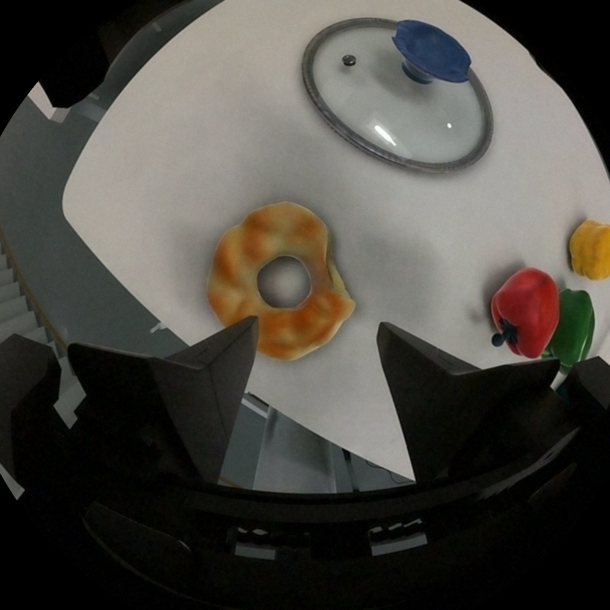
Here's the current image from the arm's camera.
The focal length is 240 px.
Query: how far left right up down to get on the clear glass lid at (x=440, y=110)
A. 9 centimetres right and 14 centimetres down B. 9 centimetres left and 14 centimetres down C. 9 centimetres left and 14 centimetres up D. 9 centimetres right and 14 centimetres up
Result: D. 9 centimetres right and 14 centimetres up
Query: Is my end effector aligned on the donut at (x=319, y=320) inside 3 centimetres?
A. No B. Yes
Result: B. Yes
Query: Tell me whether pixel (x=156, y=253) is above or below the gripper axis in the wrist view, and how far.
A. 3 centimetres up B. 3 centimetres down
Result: A. 3 centimetres up
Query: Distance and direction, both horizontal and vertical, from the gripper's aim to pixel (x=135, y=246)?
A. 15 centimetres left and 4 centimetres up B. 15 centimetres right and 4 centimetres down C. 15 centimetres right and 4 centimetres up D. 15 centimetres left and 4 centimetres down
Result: A. 15 centimetres left and 4 centimetres up
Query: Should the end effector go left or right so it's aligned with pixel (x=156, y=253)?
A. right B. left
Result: B. left
